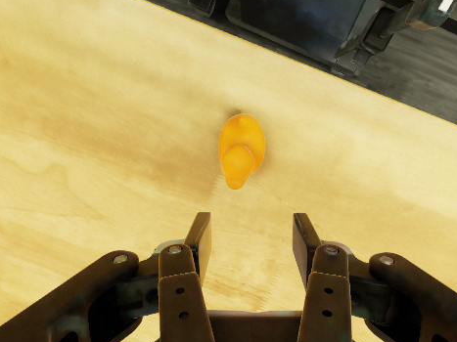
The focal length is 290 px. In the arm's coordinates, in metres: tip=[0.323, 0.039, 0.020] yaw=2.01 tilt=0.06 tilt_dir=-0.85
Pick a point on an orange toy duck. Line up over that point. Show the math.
Orange toy duck: at (236, 132)
Going straight down, the gripper lands at: (256, 177)
Offset right in the image ≈ -0.014 m
Offset up in the image ≈ 0.042 m
Image right, in the arm's axes = (cos(yaw), sin(yaw)) = (cos(2.01), sin(2.01)) = (-0.425, 0.905)
Image up, in the arm's axes = (-sin(yaw), cos(yaw)) = (-0.905, -0.425)
Move = offset right × image right + offset up × image up = -0.014 × (-0.425, 0.905) + 0.042 × (-0.905, -0.425) = (-0.032, -0.031) m
New position = tip + move = (0.323, 0.039) + (-0.032, -0.031) = (0.291, 0.008) m
Length of the move = √((-0.032)² + (-0.031)²) = 0.045 m
Lined up already (within 0.02 m)? 0.045 ≥ 0.02, so no
